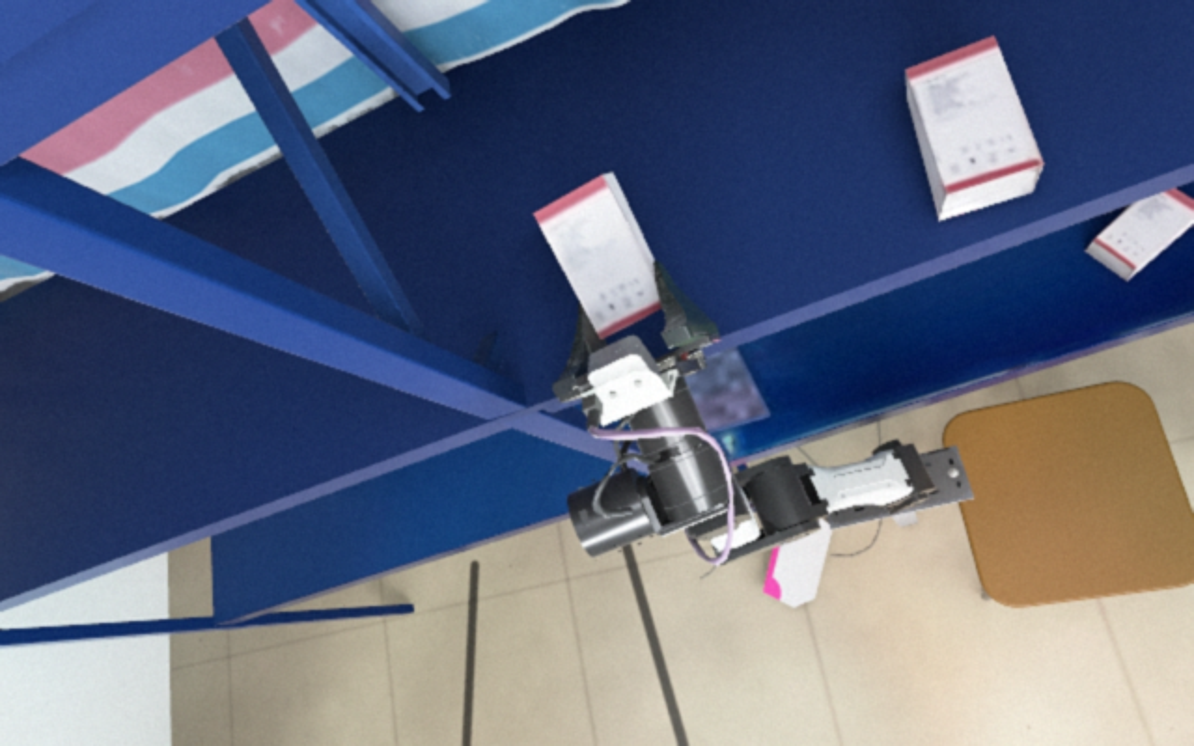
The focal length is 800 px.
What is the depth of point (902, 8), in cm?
73.1
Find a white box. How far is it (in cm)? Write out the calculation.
Position in the image: (579, 221)
Opposite edges: (572, 192), (639, 320)
Apparent span = √((639 - 572)² + (320 - 192)²) = 144 px
Physical span ≈ 12.2 cm
Distance from the camera = focal length · physical span / apparent span = 800 · 12.2 / 144 = 67.8 cm
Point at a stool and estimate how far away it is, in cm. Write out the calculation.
Position in the image: (1064, 480)
Opposite edges: (1050, 393), (1092, 598)
Apparent span = √((1092 - 1050)² + (598 - 393)²) = 209 px
Physical span ≈ 34.9 cm
Distance from the camera = focal length · physical span / apparent span = 800 · 34.9 / 209 = 133.6 cm
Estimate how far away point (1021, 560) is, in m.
1.373
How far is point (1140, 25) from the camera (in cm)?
65.0
